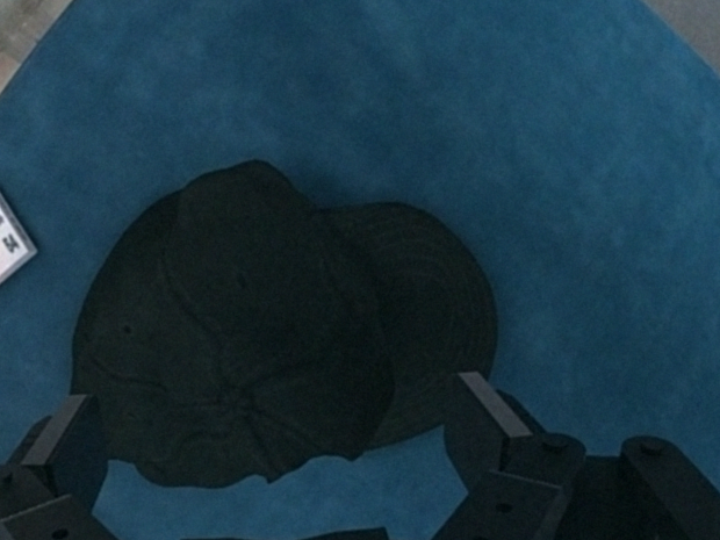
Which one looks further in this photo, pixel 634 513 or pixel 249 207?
pixel 249 207

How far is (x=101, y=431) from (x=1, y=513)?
0.055m

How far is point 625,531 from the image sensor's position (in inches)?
3.99

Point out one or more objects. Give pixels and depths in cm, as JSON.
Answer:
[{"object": "dark baseball cap", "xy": [240, 310], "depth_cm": 23.6}]

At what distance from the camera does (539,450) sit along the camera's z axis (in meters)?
0.106

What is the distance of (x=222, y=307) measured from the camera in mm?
235

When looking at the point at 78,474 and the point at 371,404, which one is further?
the point at 371,404

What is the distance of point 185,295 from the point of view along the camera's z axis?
0.237 metres

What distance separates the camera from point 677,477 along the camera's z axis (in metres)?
0.093

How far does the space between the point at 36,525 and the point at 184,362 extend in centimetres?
17.3

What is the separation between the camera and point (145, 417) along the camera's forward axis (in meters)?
0.256

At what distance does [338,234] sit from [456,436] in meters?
0.180

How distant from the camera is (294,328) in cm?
25.7

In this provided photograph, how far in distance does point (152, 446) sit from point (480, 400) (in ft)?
0.643

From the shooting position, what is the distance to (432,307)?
1.133ft

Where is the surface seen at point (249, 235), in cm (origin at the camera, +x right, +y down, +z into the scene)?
(-4.3, -1.4, 23.5)

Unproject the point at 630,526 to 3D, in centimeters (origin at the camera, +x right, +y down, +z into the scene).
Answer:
(5.2, 4.6, 10.1)
